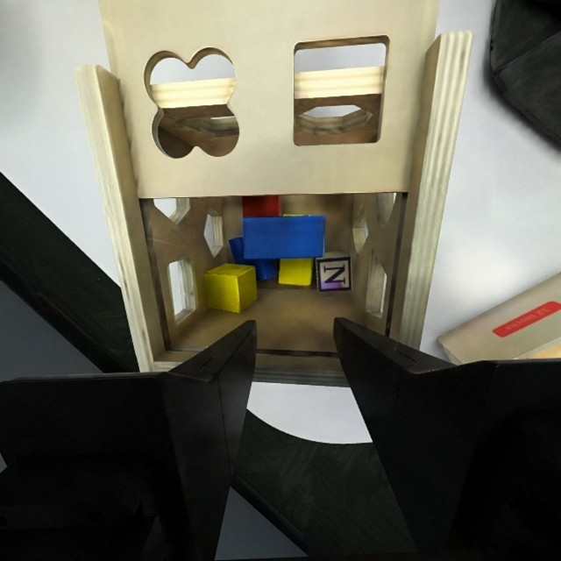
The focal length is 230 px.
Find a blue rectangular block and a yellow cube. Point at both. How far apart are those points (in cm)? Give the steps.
Blue rectangular block: at (295, 242), depth: about 16.3 cm
Yellow cube: at (228, 283), depth: about 17.1 cm
Gap in the image plane: about 5.7 cm
Depth gap = 17.1 - 16.3 = 0.8 cm
Total distance = sqrt(gap in the image plane^2 + depth gap^2) = sqrt(5.7^2 + 0.8^2) = 5.8 cm
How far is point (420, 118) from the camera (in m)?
0.086
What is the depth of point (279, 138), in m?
0.095
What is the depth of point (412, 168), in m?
0.092
